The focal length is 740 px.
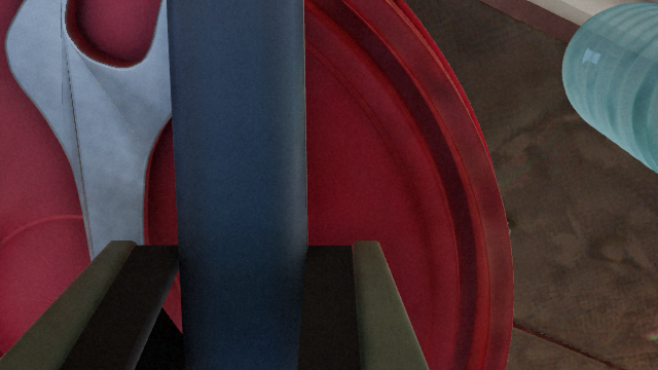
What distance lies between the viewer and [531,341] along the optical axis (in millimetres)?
390

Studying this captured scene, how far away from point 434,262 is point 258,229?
0.06m

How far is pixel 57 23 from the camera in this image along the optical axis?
5.46 inches

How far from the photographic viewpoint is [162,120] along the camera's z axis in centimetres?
14.5

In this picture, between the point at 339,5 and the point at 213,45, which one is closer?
the point at 213,45

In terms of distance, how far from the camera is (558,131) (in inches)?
13.87

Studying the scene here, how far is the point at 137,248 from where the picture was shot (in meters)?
0.12

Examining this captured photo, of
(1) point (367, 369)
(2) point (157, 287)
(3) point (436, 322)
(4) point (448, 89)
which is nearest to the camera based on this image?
(1) point (367, 369)

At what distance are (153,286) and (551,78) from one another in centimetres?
27.7

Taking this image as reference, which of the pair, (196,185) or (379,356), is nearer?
(379,356)

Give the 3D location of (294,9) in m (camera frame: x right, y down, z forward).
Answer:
(-0.005, -0.025, 0.106)

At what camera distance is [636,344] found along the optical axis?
39.0 centimetres

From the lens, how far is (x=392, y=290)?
10.4cm

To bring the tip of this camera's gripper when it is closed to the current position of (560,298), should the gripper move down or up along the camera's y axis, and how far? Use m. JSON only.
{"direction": "down", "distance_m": 0.038}

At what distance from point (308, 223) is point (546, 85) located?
221 millimetres

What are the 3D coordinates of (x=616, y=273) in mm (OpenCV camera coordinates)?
(147, 46, 377)

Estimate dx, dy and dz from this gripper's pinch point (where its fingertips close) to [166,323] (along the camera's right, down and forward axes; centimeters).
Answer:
(-1.3, 0.3, 0.0)

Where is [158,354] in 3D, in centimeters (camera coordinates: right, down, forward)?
(-2.7, 2.7, 11.6)

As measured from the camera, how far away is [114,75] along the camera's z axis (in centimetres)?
14.2

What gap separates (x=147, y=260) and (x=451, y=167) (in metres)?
0.07

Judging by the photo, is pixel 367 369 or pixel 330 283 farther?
pixel 330 283

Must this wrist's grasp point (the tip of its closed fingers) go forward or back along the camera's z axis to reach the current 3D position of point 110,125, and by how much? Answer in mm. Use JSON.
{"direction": "forward", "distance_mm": 22}

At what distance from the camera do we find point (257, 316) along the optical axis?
0.12 m

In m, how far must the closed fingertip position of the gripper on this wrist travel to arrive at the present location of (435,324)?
0.06

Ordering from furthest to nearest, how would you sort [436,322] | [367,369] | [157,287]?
[436,322], [157,287], [367,369]

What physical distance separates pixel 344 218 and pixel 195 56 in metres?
0.06
